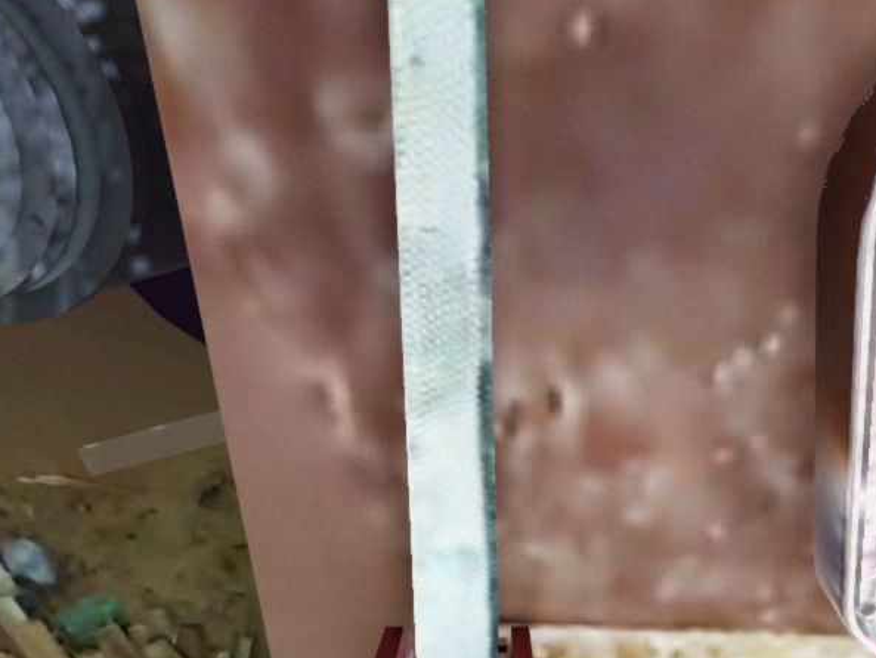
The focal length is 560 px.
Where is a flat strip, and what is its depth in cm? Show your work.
Pixel: (433, 397)
Edge pixels: (404, 389), (493, 387)
Span in pixels = √((493 - 404)² + (389 - 387)²) = 89 px
True span ≈ 1.6 cm
Depth = focal length · true span / span in pixels = 560 · 1.6 / 89 = 10.1 cm
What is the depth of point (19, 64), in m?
0.198
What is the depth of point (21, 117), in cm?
20.4
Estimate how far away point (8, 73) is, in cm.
19.8
